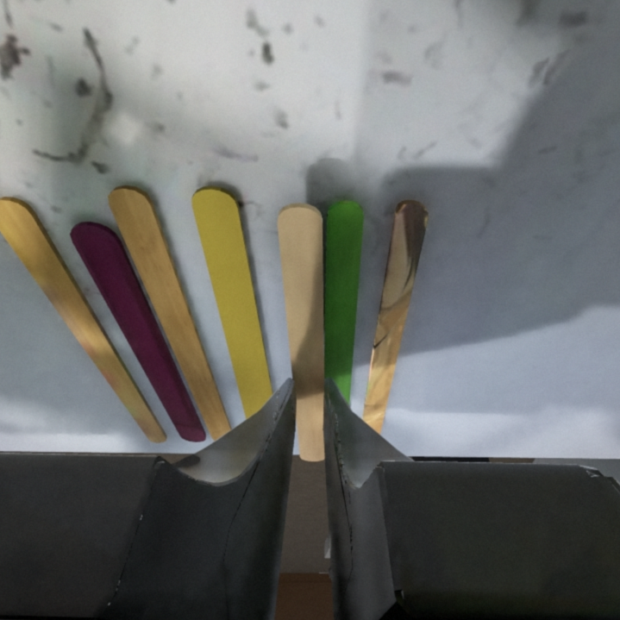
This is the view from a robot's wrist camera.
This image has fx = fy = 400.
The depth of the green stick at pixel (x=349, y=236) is 4.3 in.
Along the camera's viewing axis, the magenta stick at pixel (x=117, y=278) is 4.8 in out.
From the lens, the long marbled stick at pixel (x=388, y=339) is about 5.4 in away.
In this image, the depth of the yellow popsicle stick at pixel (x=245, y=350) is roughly 5.7 in.
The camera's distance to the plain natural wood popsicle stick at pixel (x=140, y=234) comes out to 4.3 in.
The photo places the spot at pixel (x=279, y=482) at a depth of 4.2 in.
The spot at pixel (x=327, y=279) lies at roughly 4.7 in from the camera.
